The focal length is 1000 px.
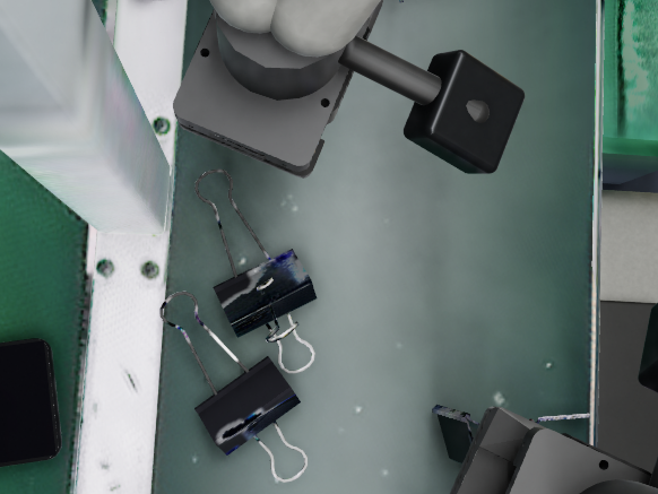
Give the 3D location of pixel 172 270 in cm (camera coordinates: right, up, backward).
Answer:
(-9.1, -1.4, -57.9)

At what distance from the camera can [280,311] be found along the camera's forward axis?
57.1 centimetres

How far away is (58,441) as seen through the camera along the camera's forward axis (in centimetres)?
55.9

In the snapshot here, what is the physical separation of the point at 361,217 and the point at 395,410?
0.114m

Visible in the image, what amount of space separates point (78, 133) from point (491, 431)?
0.212 metres

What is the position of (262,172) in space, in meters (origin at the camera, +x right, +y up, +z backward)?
(-0.039, 0.044, -0.590)

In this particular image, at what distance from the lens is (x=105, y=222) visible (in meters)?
0.538

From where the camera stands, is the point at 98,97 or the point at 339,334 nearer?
the point at 98,97

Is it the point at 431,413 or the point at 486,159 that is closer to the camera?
the point at 486,159

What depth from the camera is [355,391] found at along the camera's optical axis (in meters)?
0.577

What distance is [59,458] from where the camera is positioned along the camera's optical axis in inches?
22.31

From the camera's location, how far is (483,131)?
43.3 centimetres

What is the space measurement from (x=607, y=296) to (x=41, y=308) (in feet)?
2.484

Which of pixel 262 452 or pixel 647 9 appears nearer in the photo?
pixel 262 452

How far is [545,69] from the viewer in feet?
1.997

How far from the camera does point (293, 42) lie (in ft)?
1.248

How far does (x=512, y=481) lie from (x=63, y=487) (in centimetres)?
27.7

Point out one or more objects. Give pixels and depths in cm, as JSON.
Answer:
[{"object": "black smartphone", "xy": [0, 381], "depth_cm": 56.1}, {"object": "black binder clip", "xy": [254, 285], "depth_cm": 56.9}]
